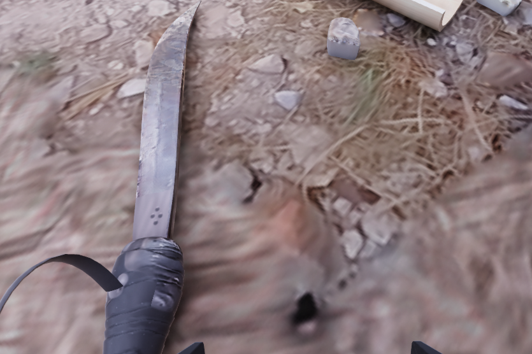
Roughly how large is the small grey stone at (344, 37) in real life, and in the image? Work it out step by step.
Actual span ≈ 3.8 cm
Endpoints: (341, 57), (347, 18)
Apparent span = √((347 − 341)² + (57 − 18)²) = 39 px
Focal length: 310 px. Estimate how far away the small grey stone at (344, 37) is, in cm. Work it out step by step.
Depth = focal length × actual span ÷ apparent span = 310 × 3.8 ÷ 39 = 30.2 cm
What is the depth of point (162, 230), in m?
0.211
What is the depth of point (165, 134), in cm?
25.4
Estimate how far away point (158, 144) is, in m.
0.250
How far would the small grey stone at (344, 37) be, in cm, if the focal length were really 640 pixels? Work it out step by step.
Depth = focal length × actual span ÷ apparent span = 640 × 3.8 ÷ 39 = 62.4 cm
